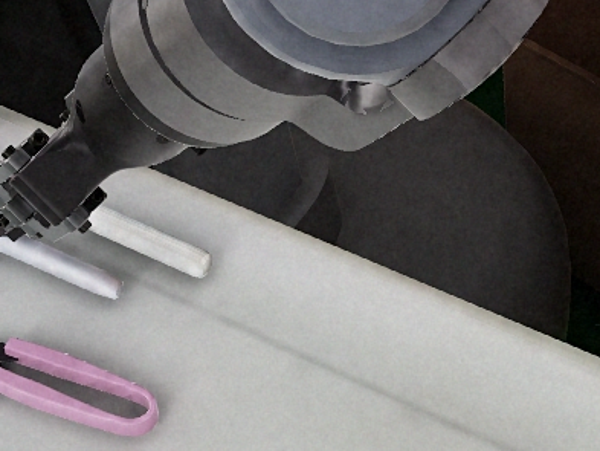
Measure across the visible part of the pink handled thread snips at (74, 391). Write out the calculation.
Real span: about 2.4 cm
Edges: (66, 418), (85, 362)
Span in the image = sqrt((85 - 66)^2 + (418 - 362)^2) = 59 px
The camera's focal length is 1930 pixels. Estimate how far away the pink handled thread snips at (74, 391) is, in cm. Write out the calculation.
Distance from the camera = focal length * real span / span in the image = 1930 * 2.4 / 59 = 78.5 cm
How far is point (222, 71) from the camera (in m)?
0.615
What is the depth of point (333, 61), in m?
0.574
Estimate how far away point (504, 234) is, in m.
1.482
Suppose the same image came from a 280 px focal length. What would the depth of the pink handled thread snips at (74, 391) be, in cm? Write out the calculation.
Distance from the camera = focal length * real span / span in the image = 280 * 2.4 / 59 = 11.4 cm
